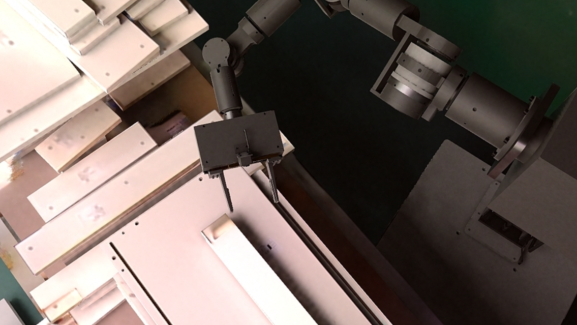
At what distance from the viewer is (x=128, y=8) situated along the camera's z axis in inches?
57.31

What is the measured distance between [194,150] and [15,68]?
41.5 cm

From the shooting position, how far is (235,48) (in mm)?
1343

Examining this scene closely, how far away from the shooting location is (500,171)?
3.875 feet

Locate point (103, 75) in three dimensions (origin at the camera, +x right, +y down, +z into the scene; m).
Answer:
(-0.382, -0.180, 1.397)

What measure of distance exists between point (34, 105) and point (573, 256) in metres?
1.105

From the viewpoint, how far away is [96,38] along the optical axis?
55.49 inches

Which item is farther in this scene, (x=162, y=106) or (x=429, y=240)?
(x=429, y=240)

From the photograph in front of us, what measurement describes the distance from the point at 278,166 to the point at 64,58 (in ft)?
1.877

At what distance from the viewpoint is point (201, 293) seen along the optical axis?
1.330 meters

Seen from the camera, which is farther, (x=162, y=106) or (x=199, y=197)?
(x=162, y=106)

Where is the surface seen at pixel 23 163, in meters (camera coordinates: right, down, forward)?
(-0.650, 0.001, 1.654)

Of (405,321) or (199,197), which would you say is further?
(405,321)

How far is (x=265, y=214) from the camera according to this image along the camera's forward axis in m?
1.400

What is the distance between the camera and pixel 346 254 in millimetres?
1622

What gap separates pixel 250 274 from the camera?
1315 millimetres

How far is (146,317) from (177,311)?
64mm
